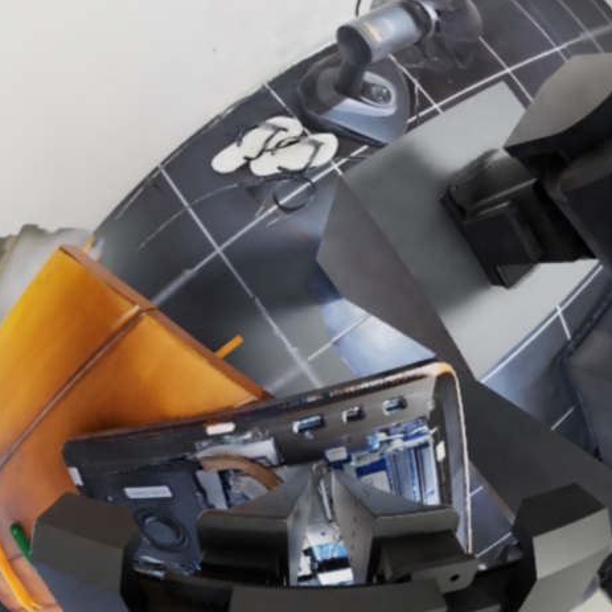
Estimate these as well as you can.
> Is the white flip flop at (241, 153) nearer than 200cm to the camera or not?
Yes
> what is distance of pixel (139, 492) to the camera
15.5cm
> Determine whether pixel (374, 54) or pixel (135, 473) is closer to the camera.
Pixel (135, 473)
